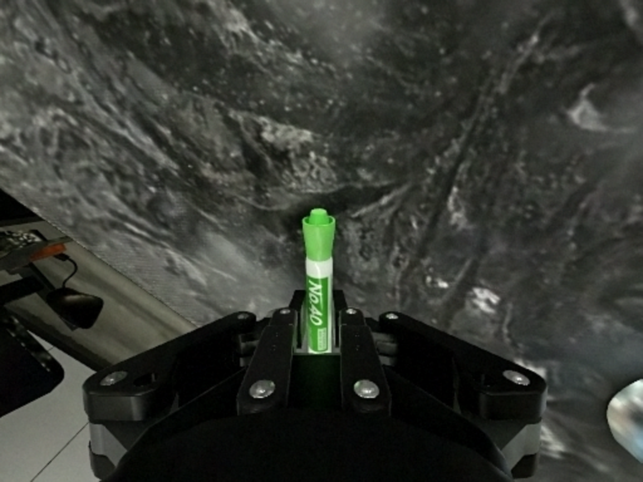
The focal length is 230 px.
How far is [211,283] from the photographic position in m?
0.19

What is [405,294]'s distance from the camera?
0.20 metres

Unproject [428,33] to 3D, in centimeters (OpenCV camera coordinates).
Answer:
(6.9, -13.4, 14.9)

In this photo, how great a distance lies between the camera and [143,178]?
0.565ft

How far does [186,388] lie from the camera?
0.09 m

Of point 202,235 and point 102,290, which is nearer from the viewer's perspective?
point 202,235

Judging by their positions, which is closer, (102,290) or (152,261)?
(152,261)

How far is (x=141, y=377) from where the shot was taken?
2.64 inches

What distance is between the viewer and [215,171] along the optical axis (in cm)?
17.1

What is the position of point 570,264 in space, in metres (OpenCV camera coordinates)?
(0.203, 0.019, 0.187)

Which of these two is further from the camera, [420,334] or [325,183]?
[325,183]

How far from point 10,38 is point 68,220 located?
120mm

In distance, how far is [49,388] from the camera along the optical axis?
30.6 cm

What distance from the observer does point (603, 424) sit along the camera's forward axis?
0.751ft

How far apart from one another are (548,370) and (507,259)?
0.12 metres

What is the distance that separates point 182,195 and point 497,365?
0.672 feet

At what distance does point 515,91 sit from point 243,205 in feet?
0.68
